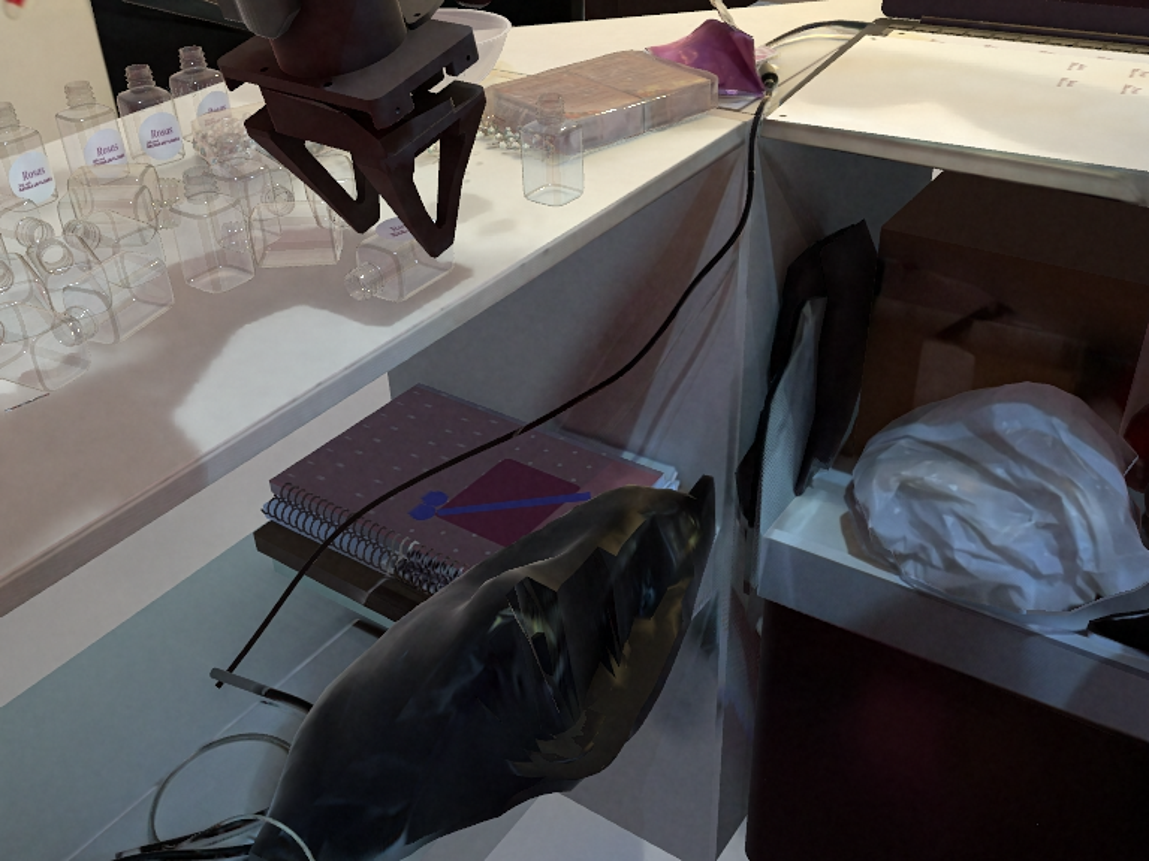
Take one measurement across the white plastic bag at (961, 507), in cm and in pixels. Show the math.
Real size ≈ 18.9 cm
Edge pixels: (866, 518), (1126, 489)
Apparent size = √((1126 − 866)² + (518 − 489)²) = 262 px
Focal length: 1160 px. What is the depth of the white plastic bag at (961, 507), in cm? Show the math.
Depth = focal length × real size ÷ apparent size = 1160 × 18.9 ÷ 262 = 83.7 cm
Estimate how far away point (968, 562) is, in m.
0.872
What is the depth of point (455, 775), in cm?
62.3
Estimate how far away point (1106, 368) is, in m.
0.896
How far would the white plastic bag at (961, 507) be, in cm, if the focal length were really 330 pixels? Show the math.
Depth = focal length × real size ÷ apparent size = 330 × 18.9 ÷ 262 = 23.8 cm
